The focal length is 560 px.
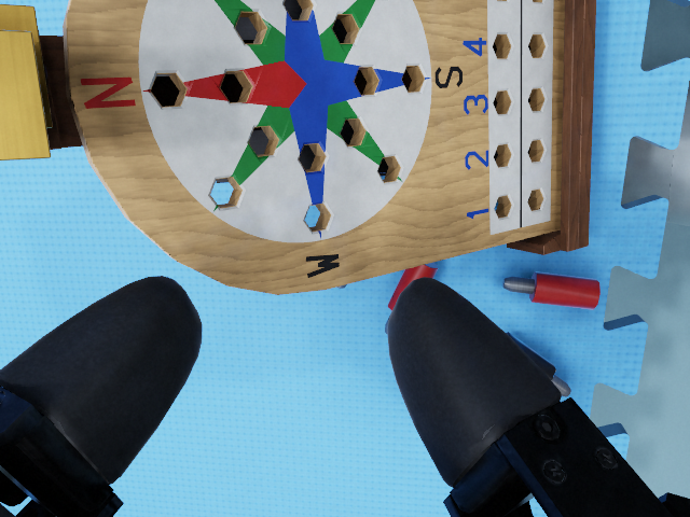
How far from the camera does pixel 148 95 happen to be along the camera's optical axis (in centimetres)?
13.8

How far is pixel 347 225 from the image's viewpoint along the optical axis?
175mm

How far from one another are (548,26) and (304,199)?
11.7 cm

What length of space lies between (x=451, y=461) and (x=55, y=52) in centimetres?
12.6

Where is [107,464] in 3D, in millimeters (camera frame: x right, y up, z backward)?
(-35, -31, -83)

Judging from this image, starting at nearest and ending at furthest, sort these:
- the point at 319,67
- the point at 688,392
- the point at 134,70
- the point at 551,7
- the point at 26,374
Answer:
1. the point at 26,374
2. the point at 134,70
3. the point at 319,67
4. the point at 551,7
5. the point at 688,392

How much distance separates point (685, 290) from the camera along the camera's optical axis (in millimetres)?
595

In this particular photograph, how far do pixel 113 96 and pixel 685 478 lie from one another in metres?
0.74

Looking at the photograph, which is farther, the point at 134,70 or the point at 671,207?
the point at 671,207

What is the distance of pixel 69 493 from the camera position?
0.08 metres

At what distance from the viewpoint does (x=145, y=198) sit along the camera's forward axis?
14.2cm

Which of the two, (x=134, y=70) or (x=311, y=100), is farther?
(x=311, y=100)

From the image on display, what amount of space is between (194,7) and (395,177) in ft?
0.26

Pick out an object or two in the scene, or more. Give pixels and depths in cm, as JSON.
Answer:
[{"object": "red peg", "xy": [575, 294], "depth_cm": 24.3}]

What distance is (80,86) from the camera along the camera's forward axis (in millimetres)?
130

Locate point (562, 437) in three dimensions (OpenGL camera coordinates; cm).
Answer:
(3.0, -2.5, -7.7)

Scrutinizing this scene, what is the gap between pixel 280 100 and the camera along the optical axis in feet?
0.51

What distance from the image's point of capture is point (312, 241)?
16.9cm
